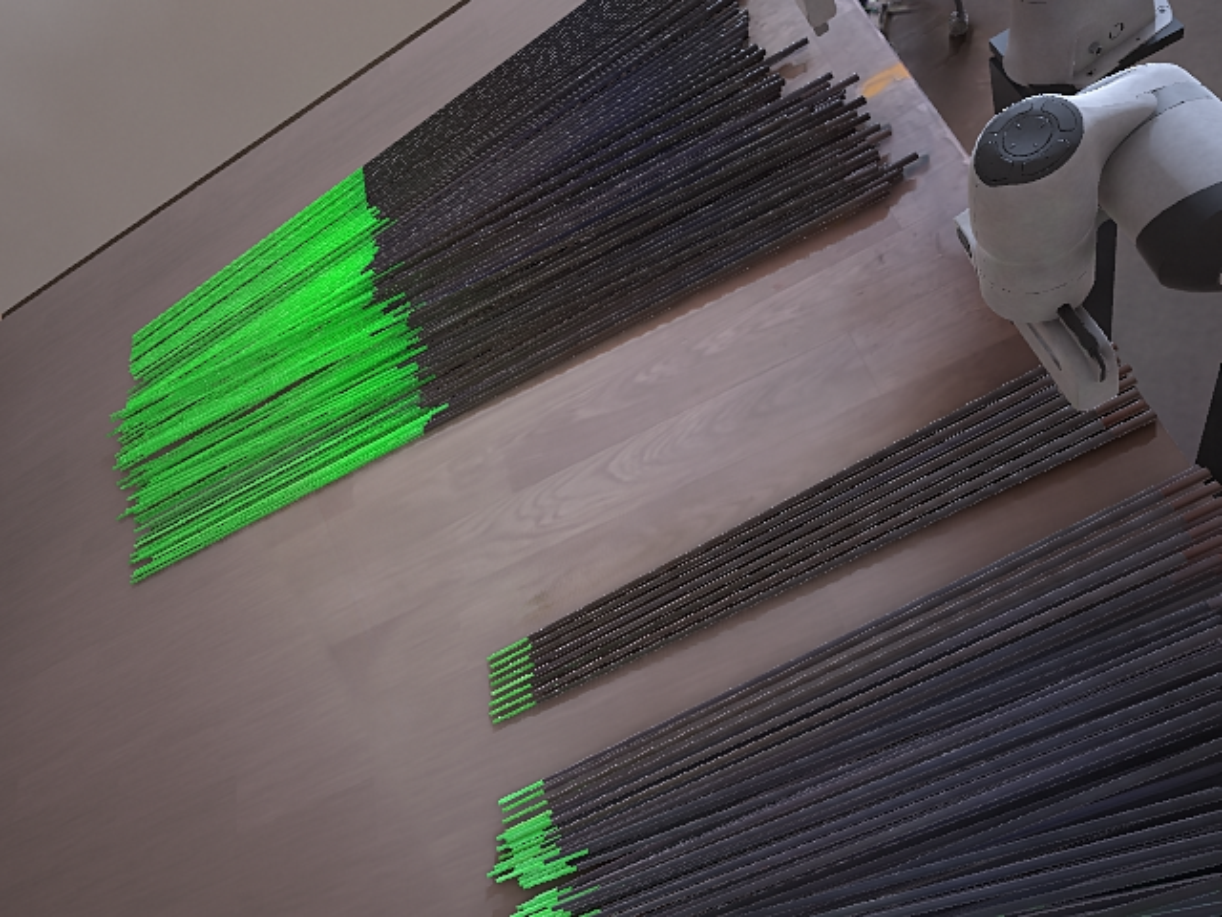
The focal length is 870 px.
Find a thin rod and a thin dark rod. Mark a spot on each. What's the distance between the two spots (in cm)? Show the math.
Thin rod: at (1089, 430), depth ≈ 107.3 cm
Thin dark rod: at (1089, 444), depth ≈ 106.6 cm
Gap in the image plane ≈ 1.7 cm
Depth gap = 107.3 - 106.6 = 0.7 cm
Total distance = √(gap in the image plane² + depth gap²) = √(1.7² + 0.7²) = 1.8 cm
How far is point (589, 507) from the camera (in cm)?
136.9
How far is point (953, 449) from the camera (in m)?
1.150
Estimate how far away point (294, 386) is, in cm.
182.6
